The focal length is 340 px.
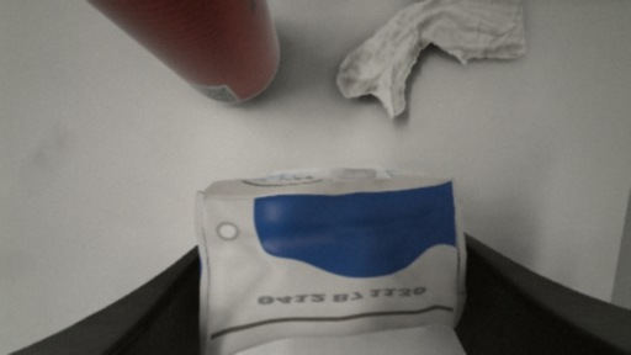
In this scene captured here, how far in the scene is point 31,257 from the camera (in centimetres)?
19.8

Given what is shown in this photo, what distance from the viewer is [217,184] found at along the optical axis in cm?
8.7

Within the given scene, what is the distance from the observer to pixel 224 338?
0.07 metres

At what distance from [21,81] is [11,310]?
0.445 ft

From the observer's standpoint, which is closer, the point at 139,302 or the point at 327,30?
the point at 139,302

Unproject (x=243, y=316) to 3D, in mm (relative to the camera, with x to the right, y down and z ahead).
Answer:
(-17, 32, 78)

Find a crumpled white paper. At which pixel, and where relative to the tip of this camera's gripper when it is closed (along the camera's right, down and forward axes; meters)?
(382, 57), offset (0.032, -0.092, 0.067)

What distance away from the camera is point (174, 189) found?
0.652 ft

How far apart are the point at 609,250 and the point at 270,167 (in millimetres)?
203

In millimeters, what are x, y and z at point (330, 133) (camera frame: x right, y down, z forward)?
(9, -26, 199)

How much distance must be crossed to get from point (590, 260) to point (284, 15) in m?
0.23

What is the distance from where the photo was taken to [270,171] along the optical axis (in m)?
0.20

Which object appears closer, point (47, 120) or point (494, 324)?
point (494, 324)

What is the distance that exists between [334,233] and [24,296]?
219 mm

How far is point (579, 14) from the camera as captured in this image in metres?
0.20

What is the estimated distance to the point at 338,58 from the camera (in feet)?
0.66

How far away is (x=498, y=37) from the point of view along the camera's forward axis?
0.19 m
